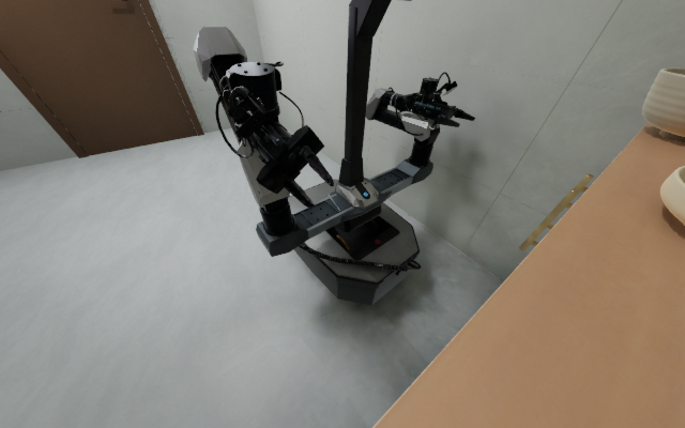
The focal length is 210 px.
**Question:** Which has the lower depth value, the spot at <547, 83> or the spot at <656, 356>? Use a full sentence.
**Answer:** Between the spot at <547, 83> and the spot at <656, 356>, the lens is nearest to the spot at <656, 356>.

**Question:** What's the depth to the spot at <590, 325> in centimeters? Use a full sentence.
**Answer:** Measured from the camera, the spot at <590, 325> is 11.0 centimeters away.

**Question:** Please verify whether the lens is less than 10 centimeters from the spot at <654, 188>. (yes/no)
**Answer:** no

